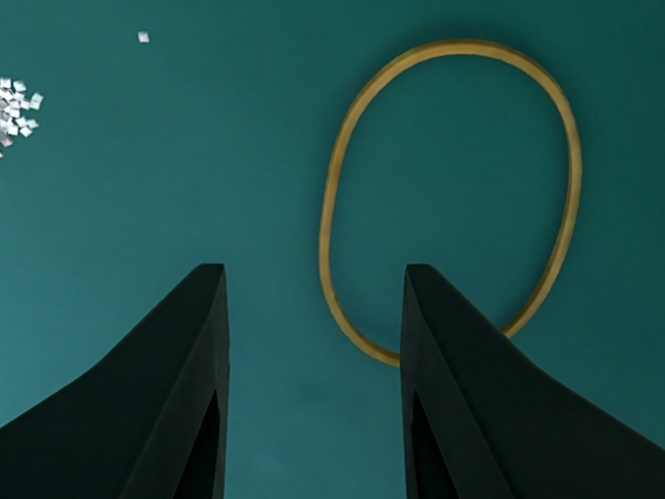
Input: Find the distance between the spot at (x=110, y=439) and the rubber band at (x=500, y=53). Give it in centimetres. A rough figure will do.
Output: approx. 7cm
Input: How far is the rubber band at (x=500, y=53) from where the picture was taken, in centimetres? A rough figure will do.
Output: approx. 12cm
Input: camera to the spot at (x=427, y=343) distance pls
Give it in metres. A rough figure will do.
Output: approx. 0.10m
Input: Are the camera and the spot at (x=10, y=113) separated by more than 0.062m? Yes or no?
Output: yes
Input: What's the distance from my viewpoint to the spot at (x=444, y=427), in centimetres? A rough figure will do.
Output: approx. 9cm
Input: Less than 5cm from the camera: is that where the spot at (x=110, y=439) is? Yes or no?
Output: no
